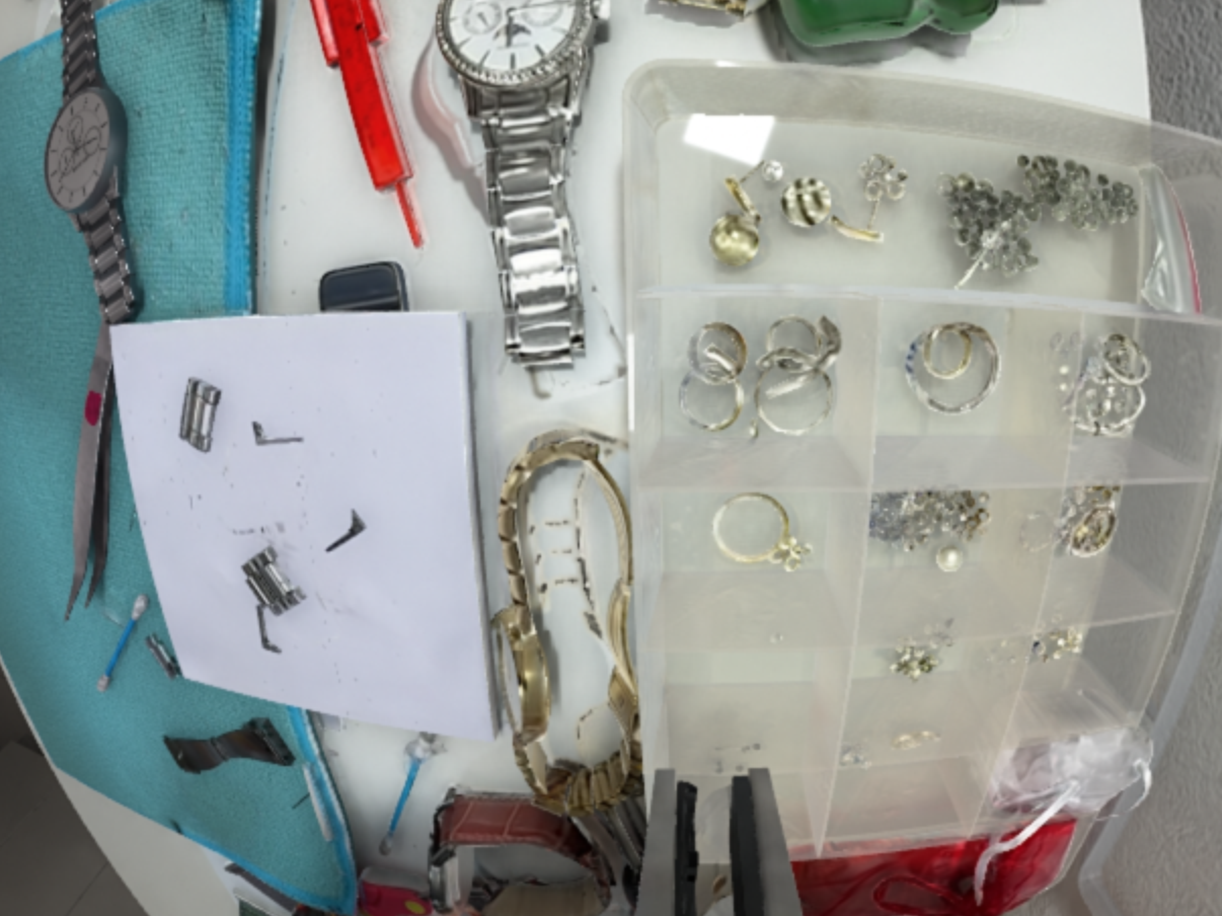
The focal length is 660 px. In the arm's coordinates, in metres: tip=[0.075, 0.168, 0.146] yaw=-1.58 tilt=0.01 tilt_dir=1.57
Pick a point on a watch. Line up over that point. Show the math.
Watch: at (495, 827)
Where the gripper would land: (705, 648)
Offset right in the picture ≈ -0.063 m
Offset up in the picture ≈ -0.061 m
Picture right, in the arm's axes = (cos(yaw), sin(yaw)) = (cos(-1.58), sin(-1.58)) = (-0.009, -1.000)
Picture up, in the arm's axes = (-sin(yaw), cos(yaw)) = (1.000, -0.009)
Move = offset right · picture right + offset up · picture up = -0.063 · (-0.009, -1.000) + (-0.061) · (1.000, -0.009) = (-0.060, 0.064) m
Target = tip + move = (0.075, 0.168) + (-0.060, 0.064) = (0.015, 0.232) m
Length of the move = √((-0.060)² + 0.064²) = 0.088 m
Lined up to begin with (within 0.02 m)? 0.088 ≥ 0.02, so no
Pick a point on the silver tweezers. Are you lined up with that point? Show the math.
Silver tweezers: at (94, 465)
Where the gripper would land: (705, 648)
Offset right in the picture ≈ -0.189 m
Offset up in the picture ≈ 0.053 m
Picture right, in the arm's axes = (cos(yaw), sin(yaw)) = (cos(-1.58), sin(-1.58)) = (-0.009, -1.000)
Picture up, in the arm's axes = (-sin(yaw), cos(yaw)) = (1.000, -0.009)
Move = offset right · picture right + offset up · picture up = -0.189 · (-0.009, -1.000) + 0.053 · (1.000, -0.009) = (0.055, 0.189) m
Target = tip + move = (0.075, 0.168) + (0.055, 0.189) = (0.130, 0.357) m
Length of the move = √(0.055² + 0.189²) = 0.197 m
Lined up (within 0.02 m)? 0.197 ≥ 0.02, so no
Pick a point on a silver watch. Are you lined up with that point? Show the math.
Silver watch: at (513, 23)
Where the gripper would land: (705, 648)
Offset right in the picture ≈ -0.042 m
Offset up in the picture ≈ 0.156 m
Picture right, in the arm's axes = (cos(yaw), sin(yaw)) = (cos(-1.58), sin(-1.58)) = (-0.009, -1.000)
Picture up, in the arm's axes = (-sin(yaw), cos(yaw)) = (1.000, -0.009)
Move = offset right · picture right + offset up · picture up = -0.042 · (-0.009, -1.000) + 0.156 · (1.000, -0.009) = (0.156, 0.041) m
Target = tip + move = (0.075, 0.168) + (0.156, 0.041) = (0.231, 0.209) m
Length of the move = √(0.156² + 0.041²) = 0.161 m
Lined up (within 0.02 m)? 0.161 ≥ 0.02, so no
